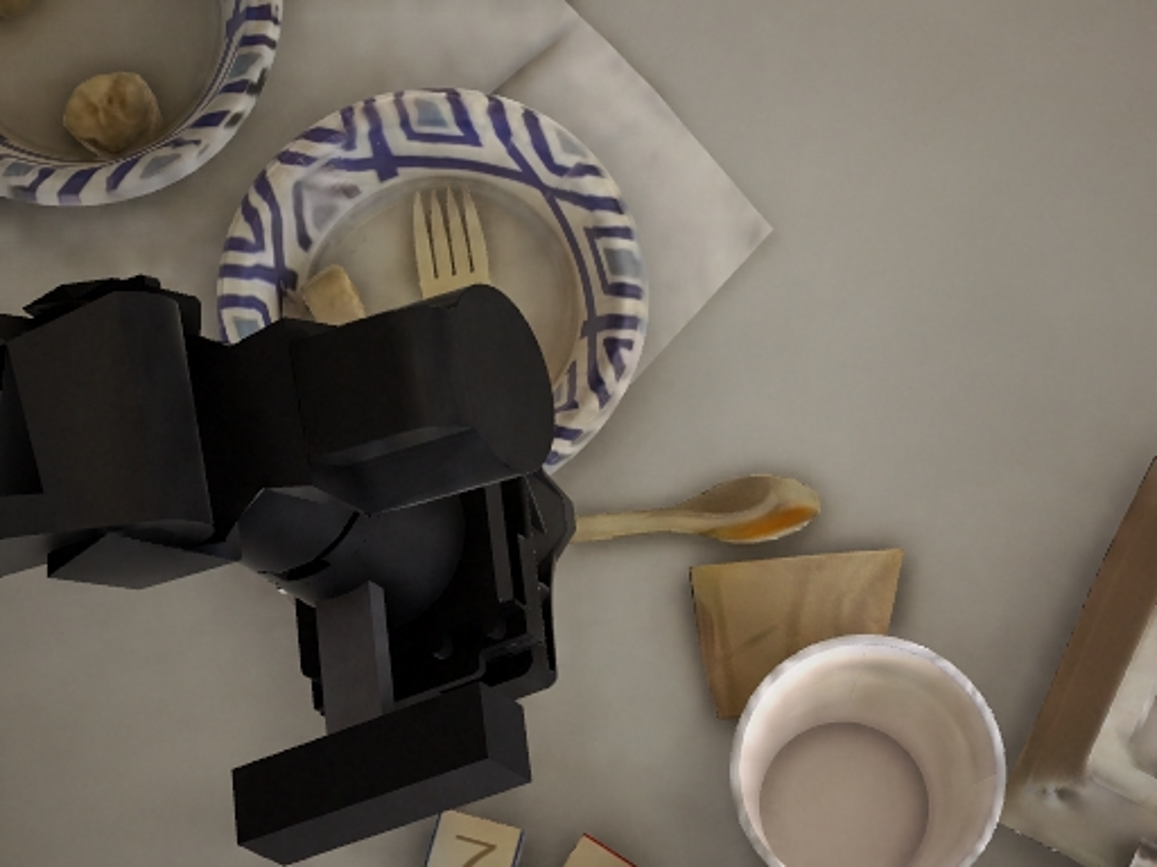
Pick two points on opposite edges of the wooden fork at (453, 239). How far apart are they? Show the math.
Real size ≈ 2.5 cm
Opposite edges: (416, 246), (483, 234)
Size in the image = sqrt((483 - 416)^2 + (246 - 234)^2) = 68 px
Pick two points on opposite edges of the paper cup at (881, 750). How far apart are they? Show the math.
Real size ≈ 8.8 cm
Opposite edges: (732, 750), (1002, 750)
Size in the image = 1002 - 732 = 270 px
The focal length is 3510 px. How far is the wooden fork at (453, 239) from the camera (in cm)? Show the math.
Distance = focal length * real size / size in the image = 3510 * 2.5 / 68 = 129.0 cm
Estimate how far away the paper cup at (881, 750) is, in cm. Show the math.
Distance = focal length * real size / size in the image = 3510 * 8.8 / 270 = 114.4 cm
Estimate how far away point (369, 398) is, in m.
0.985
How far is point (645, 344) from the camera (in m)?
1.282
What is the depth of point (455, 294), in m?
1.006
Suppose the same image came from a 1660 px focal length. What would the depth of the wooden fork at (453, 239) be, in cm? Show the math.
Distance = focal length * real size / size in the image = 1660 * 2.5 / 68 = 61.0 cm
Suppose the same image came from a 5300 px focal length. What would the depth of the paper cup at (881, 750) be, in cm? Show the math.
Distance = focal length * real size / size in the image = 5300 * 8.8 / 270 = 172.7 cm
